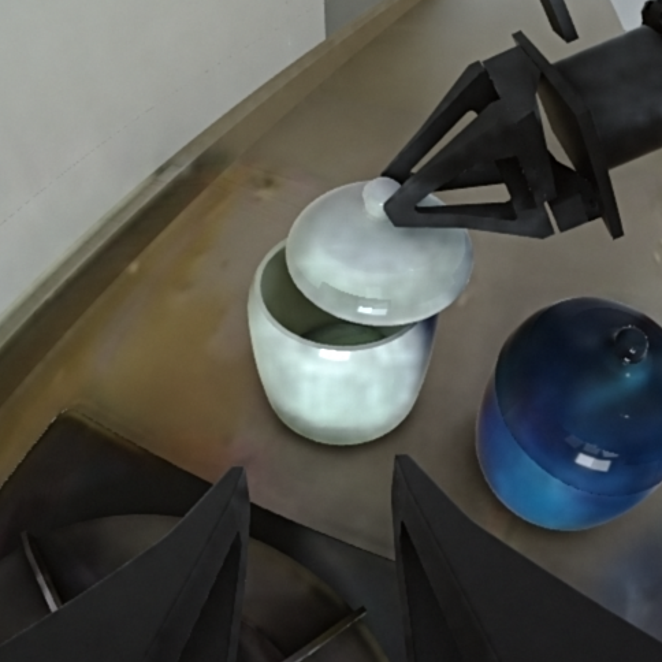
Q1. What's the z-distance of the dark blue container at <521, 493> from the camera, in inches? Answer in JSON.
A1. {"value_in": 10.4}

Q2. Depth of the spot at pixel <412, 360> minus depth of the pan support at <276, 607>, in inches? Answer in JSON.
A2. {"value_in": 2.0}

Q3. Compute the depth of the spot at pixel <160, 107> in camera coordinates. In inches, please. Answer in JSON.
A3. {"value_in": 17.1}

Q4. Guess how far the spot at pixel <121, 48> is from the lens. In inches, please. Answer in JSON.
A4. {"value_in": 14.1}

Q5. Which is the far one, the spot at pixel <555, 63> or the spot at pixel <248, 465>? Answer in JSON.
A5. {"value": "spot at pixel <248, 465>"}

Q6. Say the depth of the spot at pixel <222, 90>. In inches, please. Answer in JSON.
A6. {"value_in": 20.3}

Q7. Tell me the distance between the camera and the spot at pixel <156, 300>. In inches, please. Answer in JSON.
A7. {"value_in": 16.6}

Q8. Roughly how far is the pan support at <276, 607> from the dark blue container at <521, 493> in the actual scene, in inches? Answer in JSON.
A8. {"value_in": 5.7}

